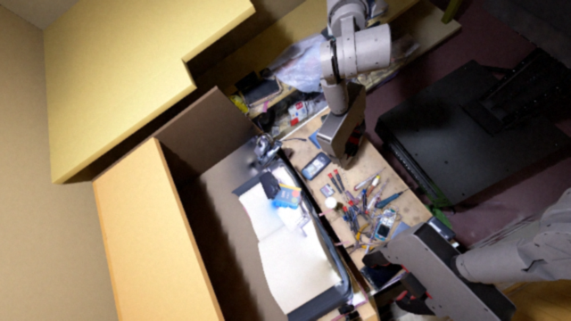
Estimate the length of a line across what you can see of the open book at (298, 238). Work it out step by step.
Physical size ≈ 19.3 cm
Edges: (261, 257), (323, 226)
Apparent size = √((323 − 261)² + (257 − 226)²) = 69 px
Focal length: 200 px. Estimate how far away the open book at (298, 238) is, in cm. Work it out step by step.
Depth = focal length × physical size ÷ apparent size = 200 × 19.3 ÷ 69 = 55.9 cm
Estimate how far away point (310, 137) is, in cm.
82.8
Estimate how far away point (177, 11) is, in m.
0.56
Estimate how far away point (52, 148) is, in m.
0.56
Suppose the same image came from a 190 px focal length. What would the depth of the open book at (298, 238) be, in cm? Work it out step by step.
Depth = focal length × physical size ÷ apparent size = 190 × 19.3 ÷ 69 = 53.1 cm
